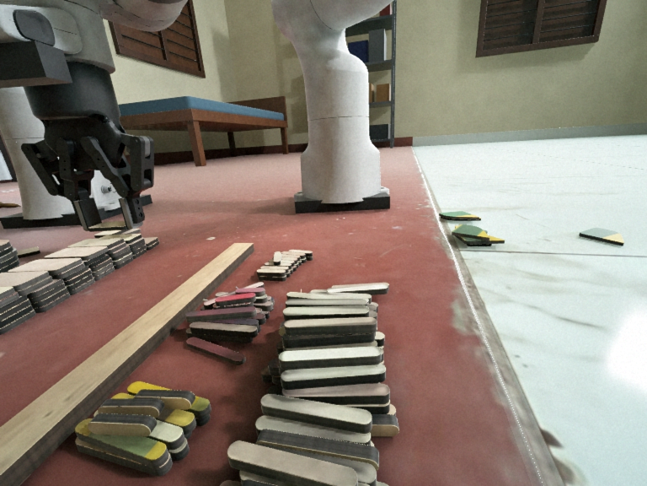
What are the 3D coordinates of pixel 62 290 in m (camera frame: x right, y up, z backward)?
(-0.235, -0.043, -0.261)

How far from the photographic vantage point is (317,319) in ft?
0.503

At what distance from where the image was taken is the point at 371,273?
27.8 cm

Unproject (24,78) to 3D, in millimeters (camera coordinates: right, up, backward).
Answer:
(-241, 133, -234)

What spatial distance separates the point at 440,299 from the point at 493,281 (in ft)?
0.260

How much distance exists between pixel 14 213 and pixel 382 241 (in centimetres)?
93.2

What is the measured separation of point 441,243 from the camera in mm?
344

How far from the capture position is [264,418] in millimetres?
125

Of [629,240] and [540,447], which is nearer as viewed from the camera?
[540,447]

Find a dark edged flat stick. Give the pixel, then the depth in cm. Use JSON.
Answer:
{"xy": [318, 380], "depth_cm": 13.0}

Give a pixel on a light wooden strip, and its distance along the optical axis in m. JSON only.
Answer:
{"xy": [18, 463], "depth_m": 0.115}

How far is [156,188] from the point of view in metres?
1.046

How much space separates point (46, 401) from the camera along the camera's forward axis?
5.54 inches

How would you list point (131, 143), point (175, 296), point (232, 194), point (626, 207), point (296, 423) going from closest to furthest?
1. point (296, 423)
2. point (175, 296)
3. point (131, 143)
4. point (626, 207)
5. point (232, 194)

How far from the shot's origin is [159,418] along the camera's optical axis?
0.421 feet

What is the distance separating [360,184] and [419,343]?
370 millimetres

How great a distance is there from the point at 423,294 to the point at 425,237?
14.9 centimetres

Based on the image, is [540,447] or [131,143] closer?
[540,447]

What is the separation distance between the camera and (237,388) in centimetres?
15.5
